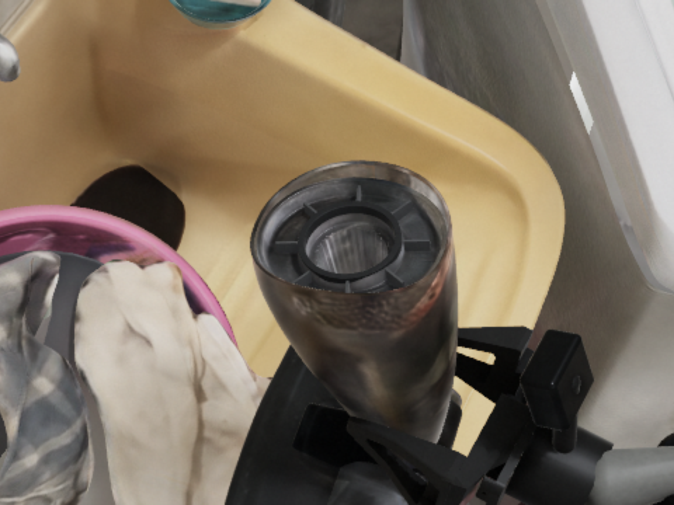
point x=211, y=25 depth (from camera) (mm): 1455
point-to-point distance point x=152, y=265–point x=374, y=271 (mm): 347
sensor-to-grey striped cloth @ x=47, y=387 distance (mm): 1259
point x=152, y=265 camera range (mm): 1359
